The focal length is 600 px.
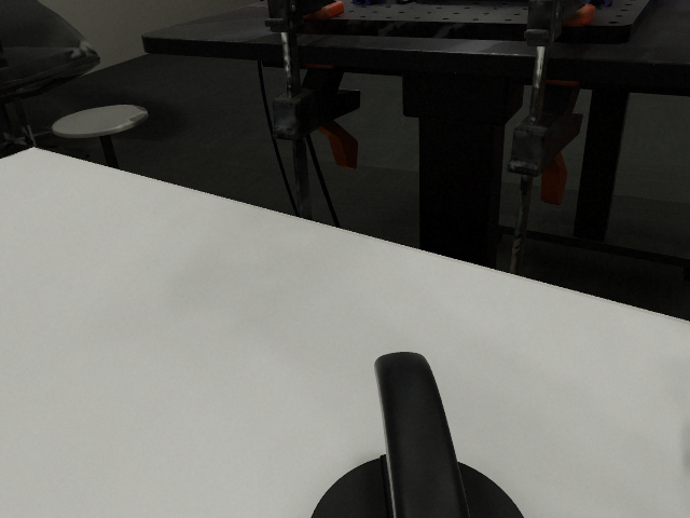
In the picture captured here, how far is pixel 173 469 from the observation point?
0.770ft

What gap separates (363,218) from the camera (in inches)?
78.69

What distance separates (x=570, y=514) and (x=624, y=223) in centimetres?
183.4

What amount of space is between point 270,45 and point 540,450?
1.349 ft

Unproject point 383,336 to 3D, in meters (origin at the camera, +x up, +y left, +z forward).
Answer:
(-0.038, -0.019, 0.299)

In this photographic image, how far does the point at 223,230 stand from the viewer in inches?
15.95

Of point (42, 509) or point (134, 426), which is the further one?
point (134, 426)

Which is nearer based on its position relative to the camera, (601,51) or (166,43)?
(601,51)

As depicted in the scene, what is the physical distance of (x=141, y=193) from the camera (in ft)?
1.526

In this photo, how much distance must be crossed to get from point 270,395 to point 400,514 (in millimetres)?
136

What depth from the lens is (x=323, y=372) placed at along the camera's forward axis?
10.94 inches

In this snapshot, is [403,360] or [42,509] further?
[42,509]

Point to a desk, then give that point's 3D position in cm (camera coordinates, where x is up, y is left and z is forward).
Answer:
(483, 54), at (14.7, -9.9, 43.2)

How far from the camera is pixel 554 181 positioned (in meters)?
0.516

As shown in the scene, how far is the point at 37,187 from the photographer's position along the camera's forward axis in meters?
0.488

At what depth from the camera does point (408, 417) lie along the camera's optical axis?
16.1cm

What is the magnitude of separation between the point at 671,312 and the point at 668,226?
46.8 centimetres

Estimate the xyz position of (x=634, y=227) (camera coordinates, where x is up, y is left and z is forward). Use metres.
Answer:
(0.097, -0.881, 1.834)
